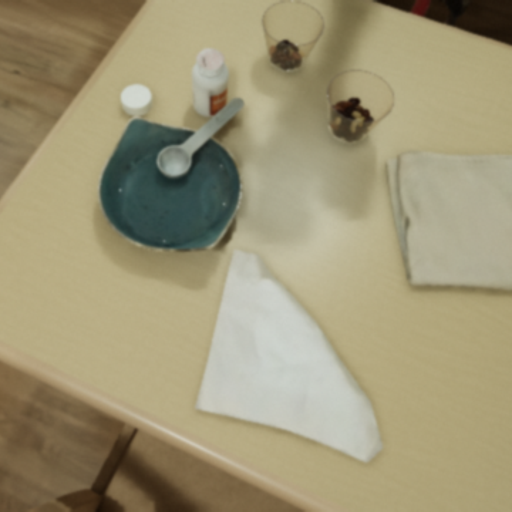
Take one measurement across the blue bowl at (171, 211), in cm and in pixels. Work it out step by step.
Actual size ≈ 18.4 cm
Edge pixels: (102, 166), (237, 211)
Apparent size = sqrt((237 - 102)^2 + (211 - 166)^2) = 142 px
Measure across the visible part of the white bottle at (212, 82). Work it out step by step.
Actual size ≈ 4.9 cm
Edge pixels: (192, 82), (228, 82)
Apparent size = 228 - 192 = 36 px
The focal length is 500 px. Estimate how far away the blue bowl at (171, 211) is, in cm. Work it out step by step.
Distance from the camera = focal length * actual size / apparent size = 500 * 18.4 / 142 = 64.8 cm
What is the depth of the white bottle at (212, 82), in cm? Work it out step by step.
Distance from the camera = focal length * actual size / apparent size = 500 * 4.9 / 36 = 68.1 cm
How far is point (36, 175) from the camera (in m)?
0.676
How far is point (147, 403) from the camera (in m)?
0.559
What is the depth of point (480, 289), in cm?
62.3
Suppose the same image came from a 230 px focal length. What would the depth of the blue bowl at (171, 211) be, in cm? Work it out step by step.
Distance from the camera = focal length * actual size / apparent size = 230 * 18.4 / 142 = 29.8 cm
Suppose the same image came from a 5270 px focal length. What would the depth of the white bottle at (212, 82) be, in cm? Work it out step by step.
Distance from the camera = focal length * actual size / apparent size = 5270 * 4.9 / 36 = 717.3 cm
